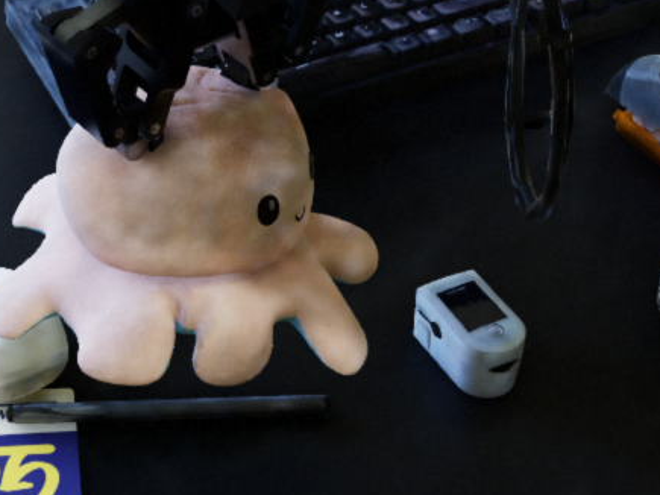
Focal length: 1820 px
* **measured depth of point [146, 192]:** 766 millimeters
* **depth at point [448, 107]:** 1110 millimeters
* **point [407, 107] range from camera:** 1107 millimeters
